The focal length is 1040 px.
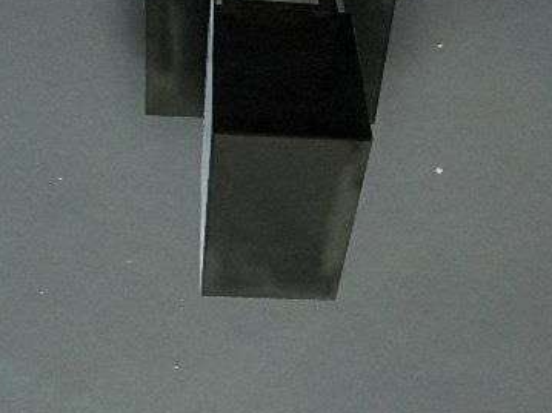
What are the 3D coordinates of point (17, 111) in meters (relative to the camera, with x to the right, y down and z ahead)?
(-0.051, -0.019, 0.204)

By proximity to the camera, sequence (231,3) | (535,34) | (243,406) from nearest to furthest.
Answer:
(231,3) → (535,34) → (243,406)

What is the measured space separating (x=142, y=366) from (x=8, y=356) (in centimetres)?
3.4

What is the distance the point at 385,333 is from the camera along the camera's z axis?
25.9 centimetres

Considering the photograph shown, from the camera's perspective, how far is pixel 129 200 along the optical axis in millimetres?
223

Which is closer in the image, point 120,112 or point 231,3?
point 231,3

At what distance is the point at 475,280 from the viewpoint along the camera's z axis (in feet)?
0.81

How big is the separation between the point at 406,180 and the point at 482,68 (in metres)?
0.03

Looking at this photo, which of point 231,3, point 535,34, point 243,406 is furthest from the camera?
point 243,406

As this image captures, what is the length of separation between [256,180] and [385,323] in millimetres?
127

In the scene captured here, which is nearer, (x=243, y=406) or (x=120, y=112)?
(x=120, y=112)

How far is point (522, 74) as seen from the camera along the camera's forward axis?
0.20 m

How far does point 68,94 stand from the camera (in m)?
0.20

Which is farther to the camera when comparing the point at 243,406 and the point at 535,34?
the point at 243,406

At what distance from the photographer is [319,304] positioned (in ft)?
0.82

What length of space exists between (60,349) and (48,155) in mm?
66

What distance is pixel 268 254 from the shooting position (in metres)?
0.15

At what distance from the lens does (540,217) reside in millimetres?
232

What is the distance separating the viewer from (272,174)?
0.447ft

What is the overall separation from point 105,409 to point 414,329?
86 mm

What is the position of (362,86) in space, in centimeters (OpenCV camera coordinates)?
(1.1, -1.6, 14.0)

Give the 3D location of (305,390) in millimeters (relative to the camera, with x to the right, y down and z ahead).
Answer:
(8, 49, 276)

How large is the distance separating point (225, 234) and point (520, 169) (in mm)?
97
